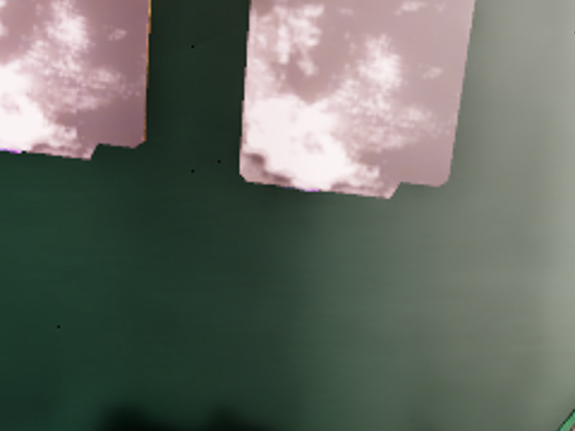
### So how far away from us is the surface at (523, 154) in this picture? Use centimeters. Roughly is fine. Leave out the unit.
23

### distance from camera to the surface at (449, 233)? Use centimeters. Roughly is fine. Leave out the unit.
24

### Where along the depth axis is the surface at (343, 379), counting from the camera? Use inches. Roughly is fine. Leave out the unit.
10

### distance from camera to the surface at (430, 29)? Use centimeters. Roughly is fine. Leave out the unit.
21

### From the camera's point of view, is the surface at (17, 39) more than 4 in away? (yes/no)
yes

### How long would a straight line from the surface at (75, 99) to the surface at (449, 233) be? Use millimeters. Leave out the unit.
76

